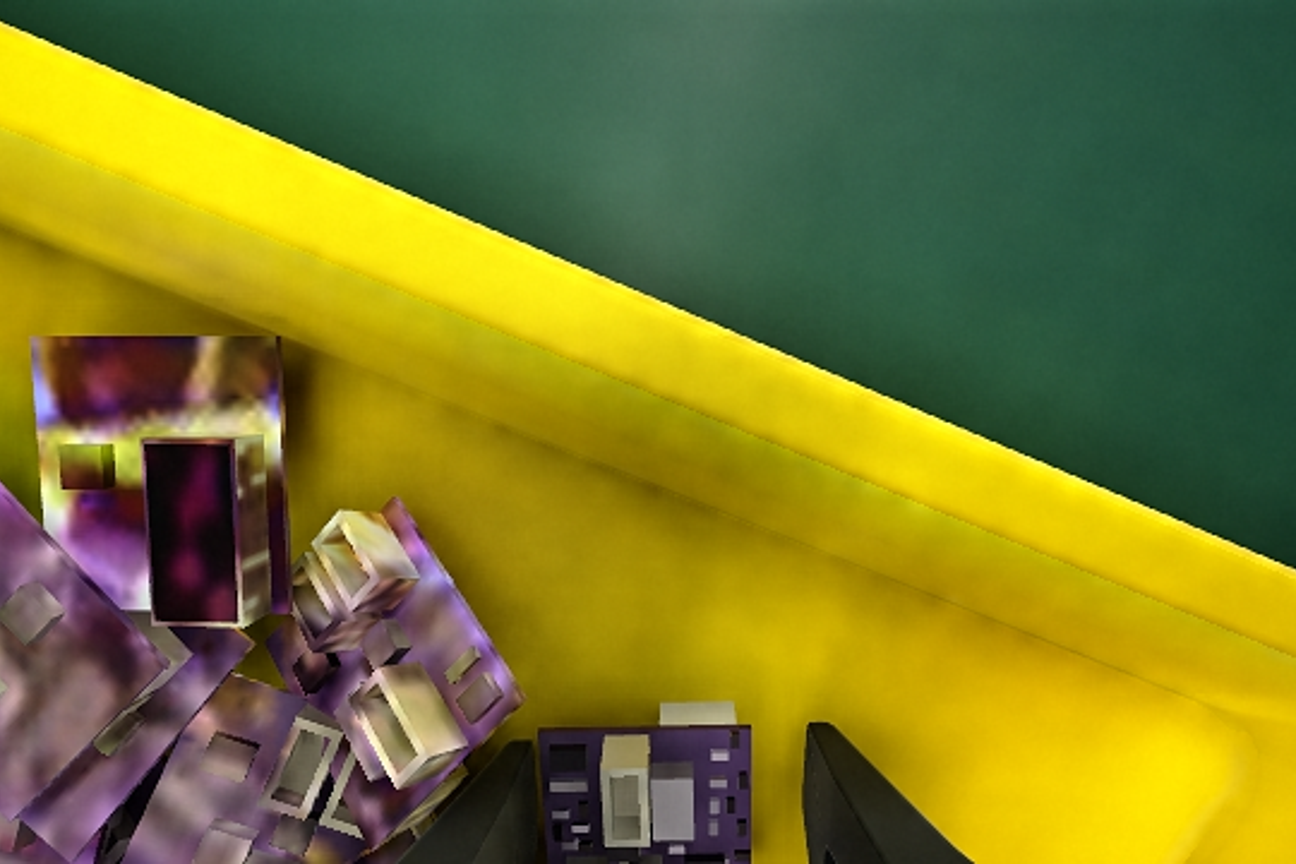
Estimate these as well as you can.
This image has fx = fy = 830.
Side to side, the width of the circuit board @ (178, 534) is about 3 centimeters.
